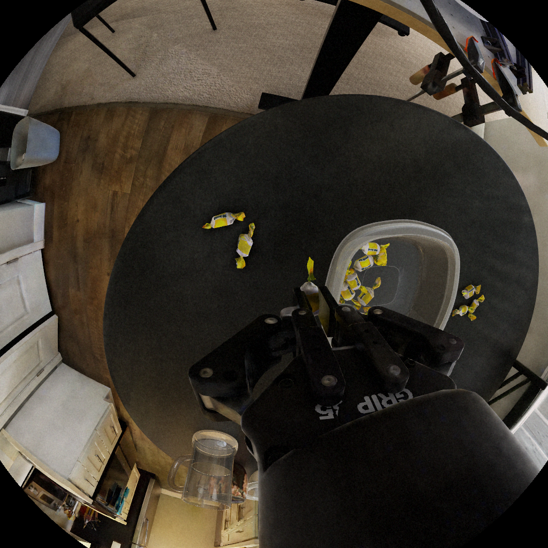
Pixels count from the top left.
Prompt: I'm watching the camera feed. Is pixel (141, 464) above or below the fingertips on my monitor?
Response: In the image, pixel (141, 464) is below the fingertips.

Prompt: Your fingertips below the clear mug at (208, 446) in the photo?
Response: No.

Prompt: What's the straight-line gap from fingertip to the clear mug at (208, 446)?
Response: It's 371 mm.

